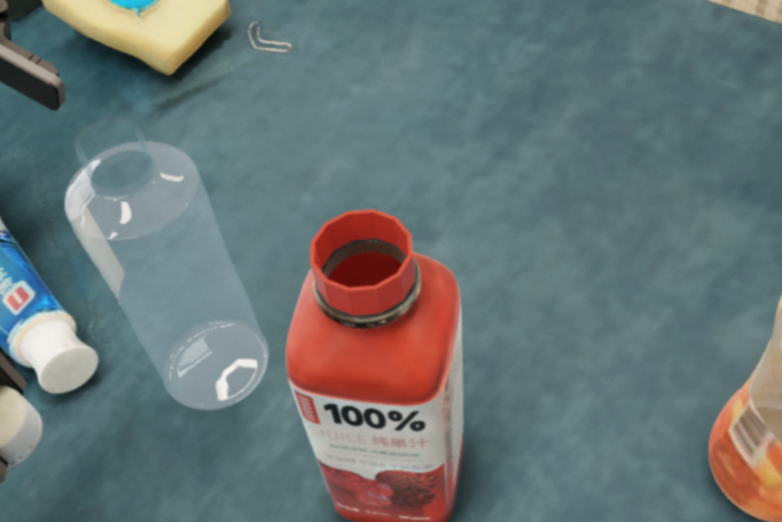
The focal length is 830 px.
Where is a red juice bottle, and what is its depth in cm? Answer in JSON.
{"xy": [393, 473], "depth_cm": 34.9}
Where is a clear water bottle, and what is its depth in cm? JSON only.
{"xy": [157, 243], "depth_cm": 33.6}
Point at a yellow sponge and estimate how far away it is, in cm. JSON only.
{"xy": [179, 7], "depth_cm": 60.1}
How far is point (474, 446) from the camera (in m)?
0.432
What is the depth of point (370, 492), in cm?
37.0
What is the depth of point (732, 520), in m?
0.407
